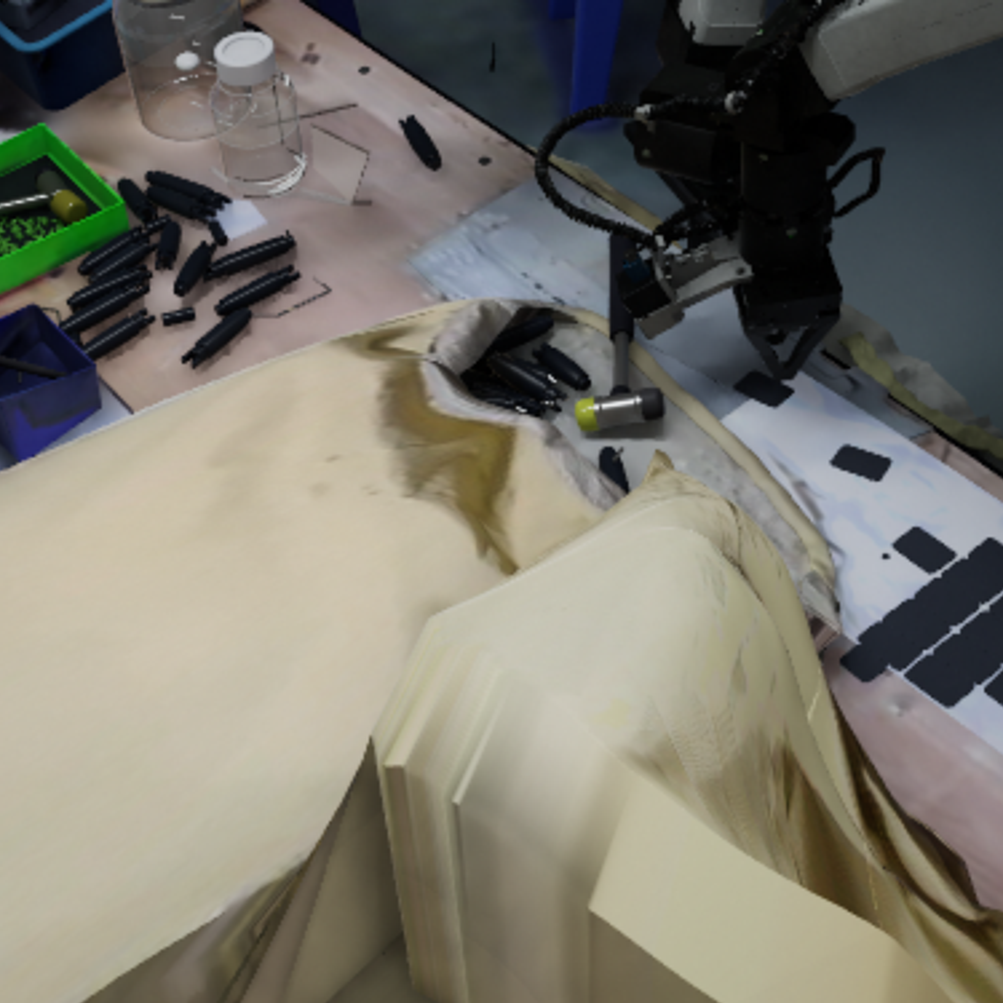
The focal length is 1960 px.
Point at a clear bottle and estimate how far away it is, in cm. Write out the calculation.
Pixel: (274, 132)
Endpoints: (216, 139), (299, 125)
Span in pixels = √((299 - 216)² + (139 - 125)²) = 84 px
Actual span ≈ 7.0 cm
Depth = focal length · actual span / span in pixels = 1960 · 7.0 / 84 = 163.3 cm
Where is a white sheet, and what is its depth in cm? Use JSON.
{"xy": [969, 651], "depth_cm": 127.5}
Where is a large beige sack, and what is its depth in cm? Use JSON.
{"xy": [530, 980], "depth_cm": 100.0}
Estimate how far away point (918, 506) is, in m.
1.360
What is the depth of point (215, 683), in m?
1.187
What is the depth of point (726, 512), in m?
1.111
